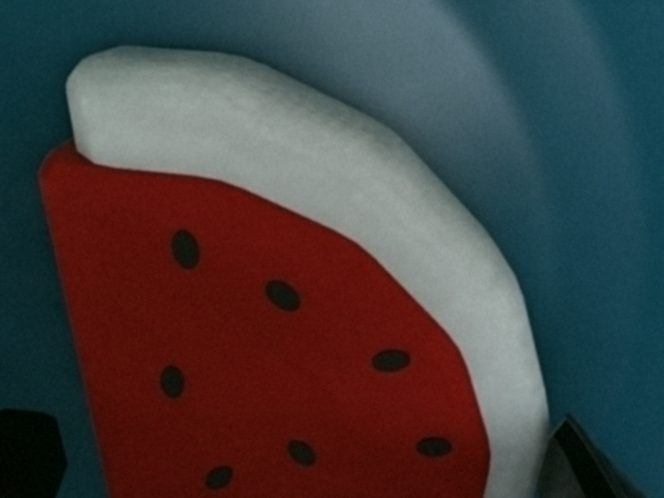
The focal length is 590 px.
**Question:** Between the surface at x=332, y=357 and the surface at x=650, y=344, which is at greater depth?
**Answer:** surface at x=650, y=344

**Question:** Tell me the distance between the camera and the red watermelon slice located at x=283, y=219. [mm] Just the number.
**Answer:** 80

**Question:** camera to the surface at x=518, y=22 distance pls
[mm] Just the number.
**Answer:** 96

